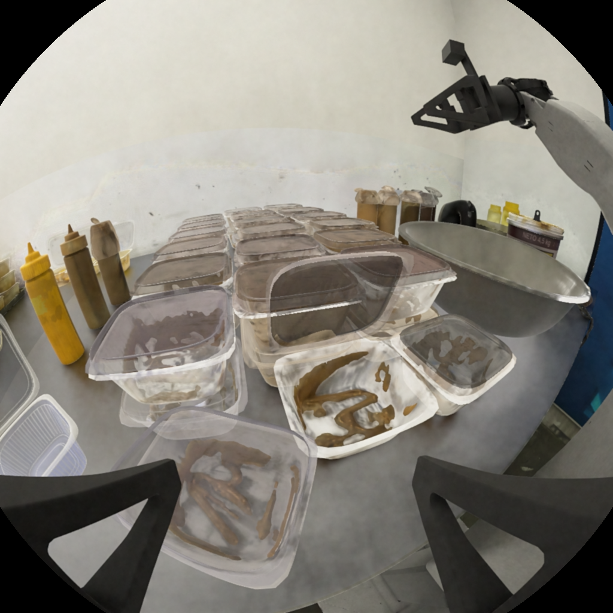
Of the wrapped caramel bottle near x=370, y=199 and the point at x=322, y=191, the one in front from the camera's view is the wrapped caramel bottle near x=370, y=199.
Comparing how far the caramel container near x=185, y=326 and the point at x=49, y=282 are from the camera, the nearer is the caramel container near x=185, y=326.
In camera coordinates, the point at x=24, y=322 has a depth of 39 cm.
Looking at the point at x=64, y=299 and the point at x=59, y=354, what sits nearer the lens is the point at x=59, y=354.
The nearer to the camera, of the point at x=66, y=334 and the point at x=243, y=163, is the point at x=66, y=334.
The wrapped caramel bottle near x=370, y=199 lies at a distance from the caramel container near x=185, y=326 of about 55 cm.
The estimated distance from the point at x=24, y=322 to the point at x=59, y=354 is 41 cm.
